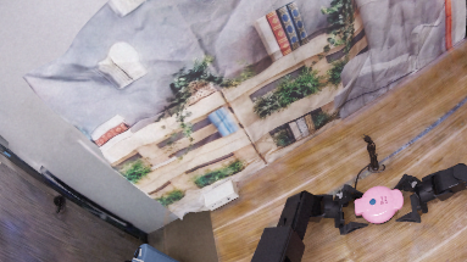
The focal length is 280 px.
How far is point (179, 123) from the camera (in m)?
0.918
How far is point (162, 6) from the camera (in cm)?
65.8
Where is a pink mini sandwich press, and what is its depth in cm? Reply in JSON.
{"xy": [377, 206], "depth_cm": 72.5}
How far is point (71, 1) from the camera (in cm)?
125.8
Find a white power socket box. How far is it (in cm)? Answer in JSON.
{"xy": [220, 196], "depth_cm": 113.4}
